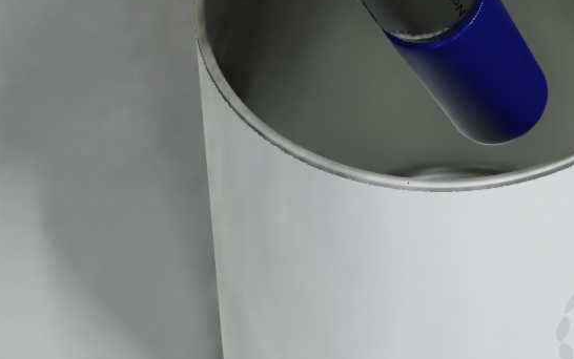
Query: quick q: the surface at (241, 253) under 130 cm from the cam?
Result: yes
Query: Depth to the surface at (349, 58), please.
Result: approx. 73.8 cm
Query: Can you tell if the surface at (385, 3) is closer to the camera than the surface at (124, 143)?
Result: yes
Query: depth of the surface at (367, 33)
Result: approx. 73.5 cm
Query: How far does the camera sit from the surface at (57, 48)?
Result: approx. 80.7 cm
